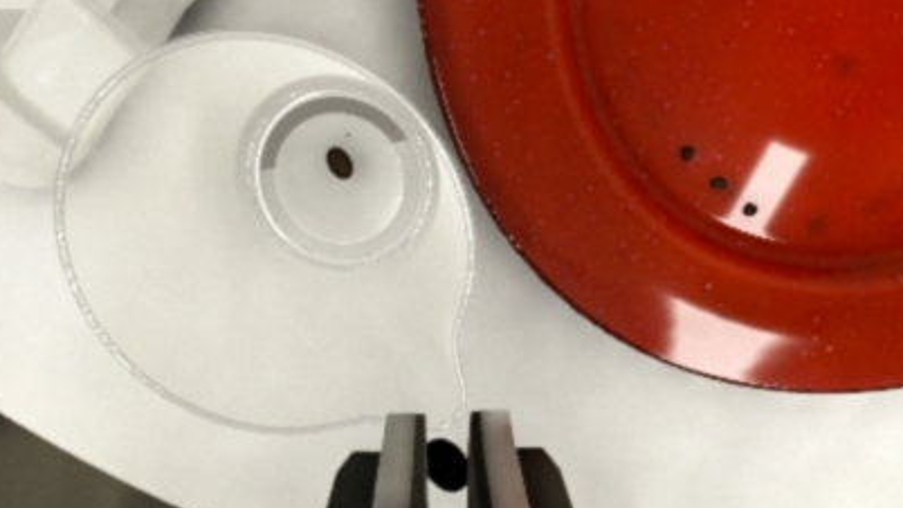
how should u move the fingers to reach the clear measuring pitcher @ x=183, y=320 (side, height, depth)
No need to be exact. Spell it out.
Seven centimetres left, zero centimetres up, five centimetres forward
